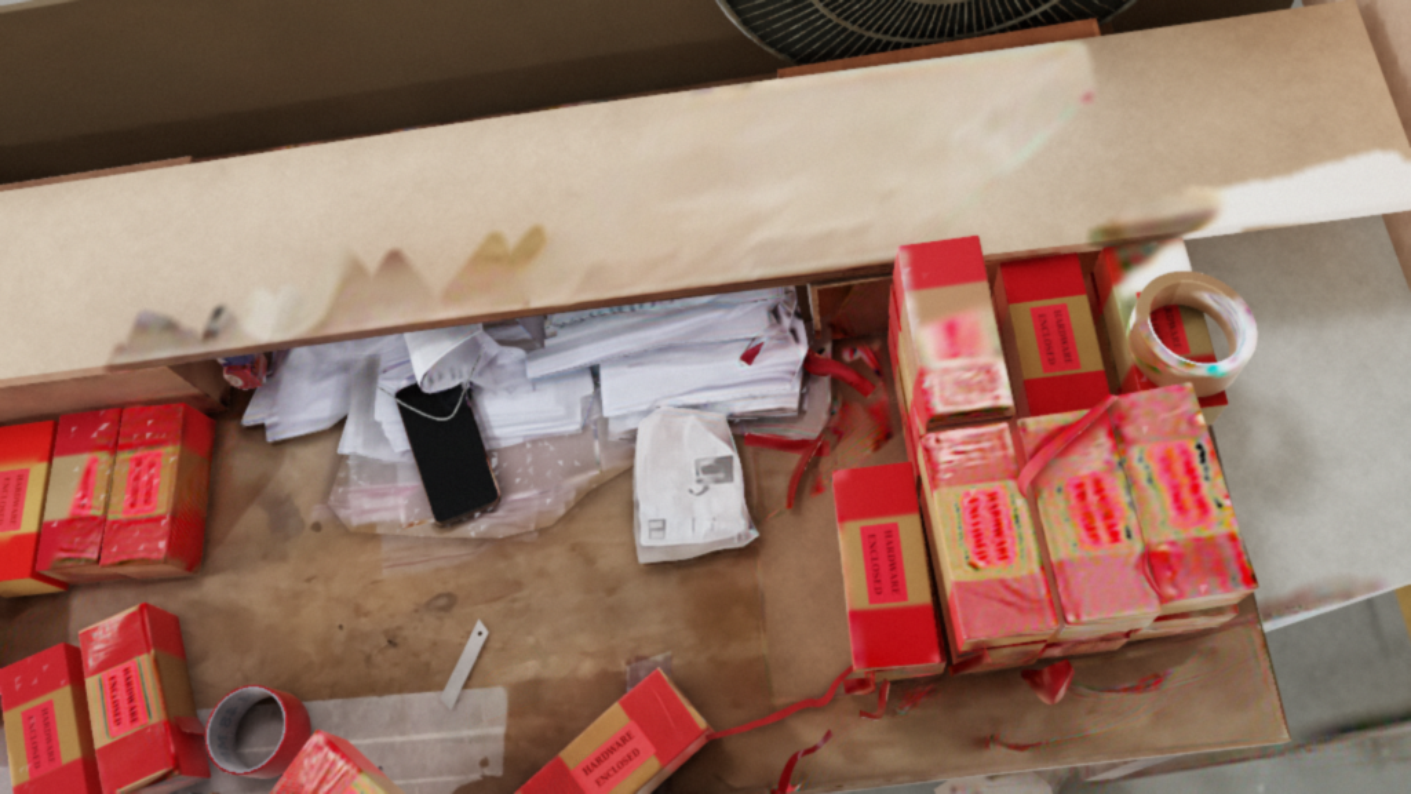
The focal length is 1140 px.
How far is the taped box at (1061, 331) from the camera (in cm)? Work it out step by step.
Physical size: about 9.3 cm
Opposite edges: (1004, 343), (1093, 326)
Size in pixels = sqrt((1093 - 1004)^2 + (343 - 326)^2) = 91 px
Depth = focal length * physical size / size in pixels = 1140 * 9.3 / 91 = 116.5 cm
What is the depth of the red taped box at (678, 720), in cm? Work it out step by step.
Physical size: about 9.5 cm
Opposite edges: (654, 671), (695, 752)
Size in pixels = sqrt((695 - 654)^2 + (752 - 671)^2) = 91 px
Depth = focal length * physical size / size in pixels = 1140 * 9.5 / 91 = 119.0 cm
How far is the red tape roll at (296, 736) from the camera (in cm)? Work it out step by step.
Physical size: about 9.9 cm
Opposite edges: (230, 692), (269, 778)
Size in pixels = sqrt((269 - 230)^2 + (778 - 692)^2) = 94 px
Depth = focal length * physical size / size in pixels = 1140 * 9.9 / 94 = 120.1 cm
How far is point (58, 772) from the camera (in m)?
1.172
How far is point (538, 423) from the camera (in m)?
1.294
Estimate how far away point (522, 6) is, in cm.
131.9
